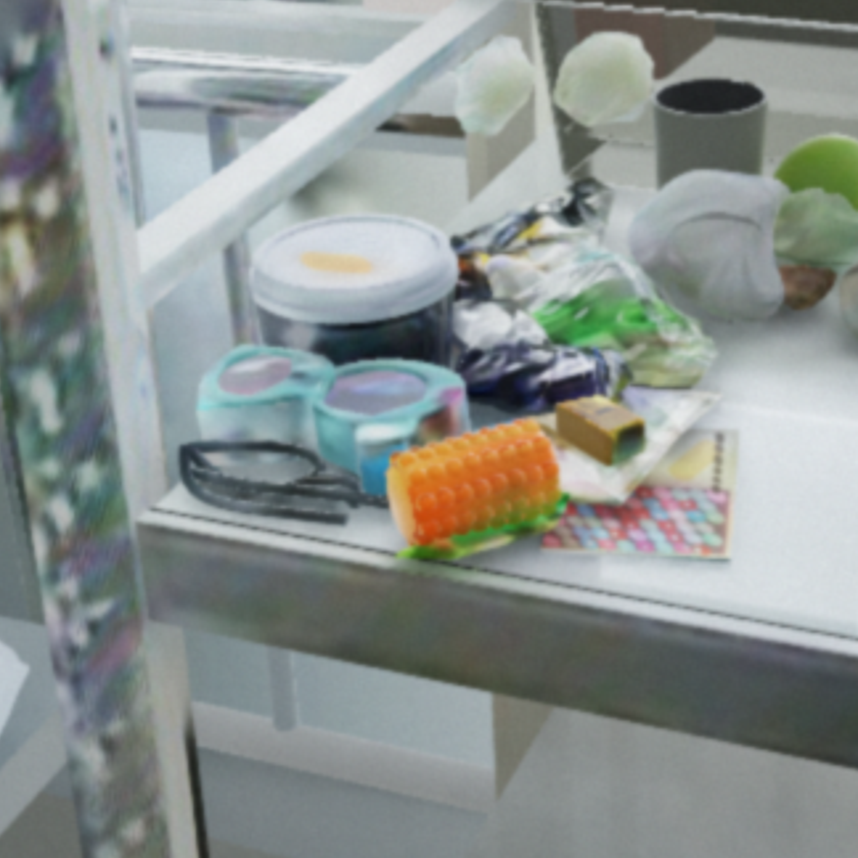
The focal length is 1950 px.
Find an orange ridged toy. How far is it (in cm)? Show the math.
Pixel: (448, 488)
Edges: (391, 513), (558, 469)
Size in the image = sqrt((558 - 391)**2 + (513 - 469)**2) = 173 px
Physical size ~ 6.7 cm
Depth = focal length * physical size / size in the image = 1950 * 6.7 / 173 = 75.5 cm
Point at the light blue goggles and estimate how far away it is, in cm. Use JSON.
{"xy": [382, 395], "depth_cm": 81.7}
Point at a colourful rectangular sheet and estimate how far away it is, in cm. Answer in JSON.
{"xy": [666, 496], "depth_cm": 77.9}
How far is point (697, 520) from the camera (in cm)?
76.1
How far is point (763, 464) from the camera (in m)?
0.801
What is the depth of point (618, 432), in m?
0.787
